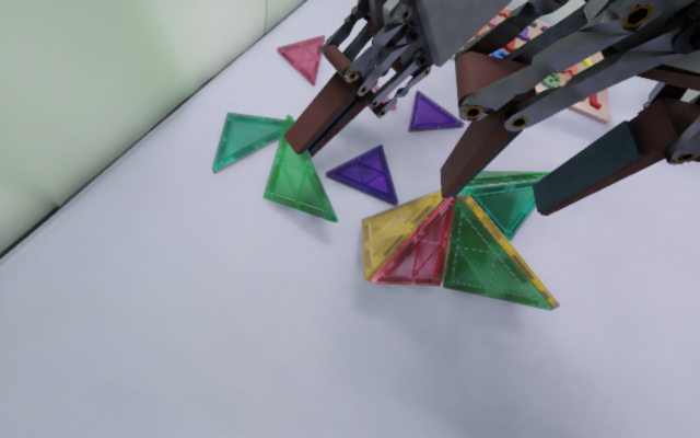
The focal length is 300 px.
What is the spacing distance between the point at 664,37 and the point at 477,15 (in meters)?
0.156

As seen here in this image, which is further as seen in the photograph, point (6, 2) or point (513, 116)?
point (6, 2)

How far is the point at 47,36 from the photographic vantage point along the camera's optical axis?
0.583 ft

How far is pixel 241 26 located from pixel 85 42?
0.176m

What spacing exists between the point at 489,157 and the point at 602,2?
0.215 ft

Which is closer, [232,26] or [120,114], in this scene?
[120,114]

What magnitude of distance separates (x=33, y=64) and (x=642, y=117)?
32.4 centimetres

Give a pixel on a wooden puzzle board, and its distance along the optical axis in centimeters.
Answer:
(585, 111), 40.6 centimeters

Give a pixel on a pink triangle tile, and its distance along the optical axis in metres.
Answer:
[432,244], 0.220 metres

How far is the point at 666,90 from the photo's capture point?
122 millimetres

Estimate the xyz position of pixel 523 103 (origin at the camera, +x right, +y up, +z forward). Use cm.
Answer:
(6.2, 4.1, 10.6)

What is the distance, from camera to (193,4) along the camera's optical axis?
266mm

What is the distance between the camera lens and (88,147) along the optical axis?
22.6 cm

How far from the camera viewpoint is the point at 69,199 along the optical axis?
8.97 inches

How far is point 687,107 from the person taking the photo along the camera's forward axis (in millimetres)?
124

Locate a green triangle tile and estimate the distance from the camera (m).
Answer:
(488, 260), 0.219 m

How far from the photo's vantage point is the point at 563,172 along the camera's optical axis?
0.165 meters

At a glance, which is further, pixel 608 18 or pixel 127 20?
pixel 127 20

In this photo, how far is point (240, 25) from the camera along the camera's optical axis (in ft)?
1.086

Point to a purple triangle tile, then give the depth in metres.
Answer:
[428,112], 0.343 metres

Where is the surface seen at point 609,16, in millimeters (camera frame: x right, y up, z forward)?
(67, 52, 77)
